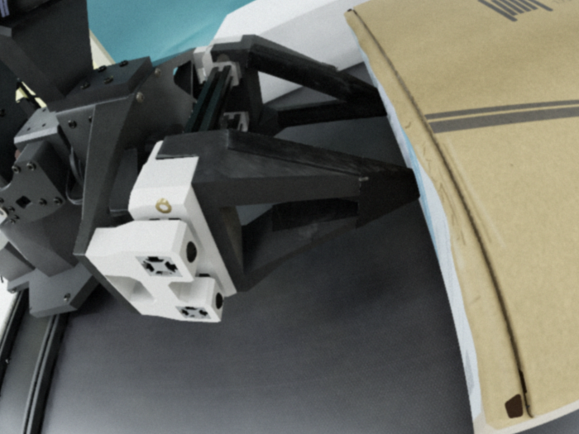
What's the spatial distance between the spot at pixel 2,321 and the brown cardboard box seen at 519,107 (m)? No need to be exact. About 0.73 metres
Which one's further back, the brown cardboard box seen at 519,107 or the spot at pixel 2,321? The spot at pixel 2,321
So how far away from us is the spot at pixel 207,93 in this picture (m)? No need to be exact. About 0.13 metres
Need depth of the spot at pixel 275,33 from the camera. Answer in m. No need to be exact. About 0.25 metres
is the spot at pixel 250,298 behind the spot at pixel 69,160 depth-wise Yes
Work out how far the spot at pixel 513,2 is from the camera's viewpoint. Answer in m. No need to be exact. About 0.09 metres
Where along the depth axis is the spot at pixel 393,326, counting from the camera (m)? No need to be exact. About 0.13 metres
